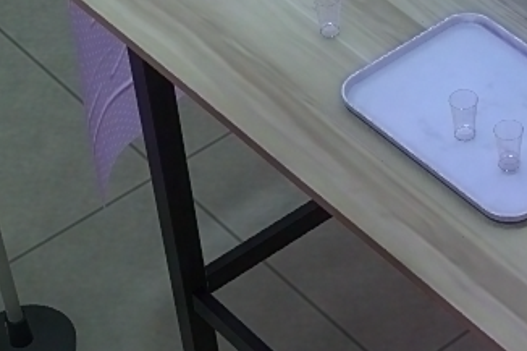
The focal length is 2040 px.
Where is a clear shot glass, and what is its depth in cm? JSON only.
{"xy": [463, 107], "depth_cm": 232.3}
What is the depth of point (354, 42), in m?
2.457
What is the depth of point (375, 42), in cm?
245.7
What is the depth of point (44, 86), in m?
3.507
